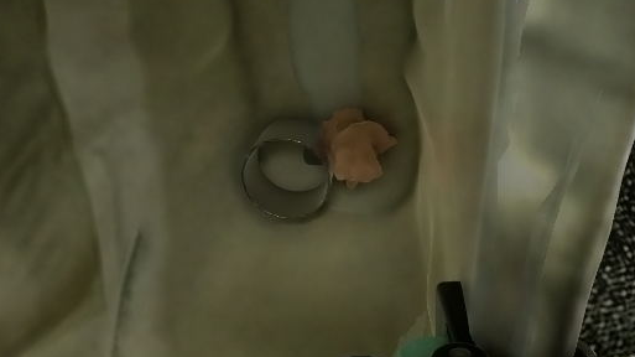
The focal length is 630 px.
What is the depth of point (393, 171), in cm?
41.1
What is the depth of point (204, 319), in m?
0.313
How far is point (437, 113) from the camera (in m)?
0.275
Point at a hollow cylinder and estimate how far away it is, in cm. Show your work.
Location: (254, 182)
Edges: (275, 121), (296, 219)
Apparent size = sqrt((296 - 275)^2 + (219 - 121)^2) = 100 px
Real size ≈ 6.3 cm
Distance from the camera = focal length * real size / apparent size = 630 * 6.3 / 100 = 39.7 cm
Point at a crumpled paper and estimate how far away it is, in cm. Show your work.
Location: (368, 139)
Edges: (328, 121), (381, 174)
Apparent size = sqrt((381 - 328)^2 + (174 - 121)^2) = 75 px
Real size ≈ 4.7 cm
Distance from the camera = focal length * real size / apparent size = 630 * 4.7 / 75 = 39.5 cm
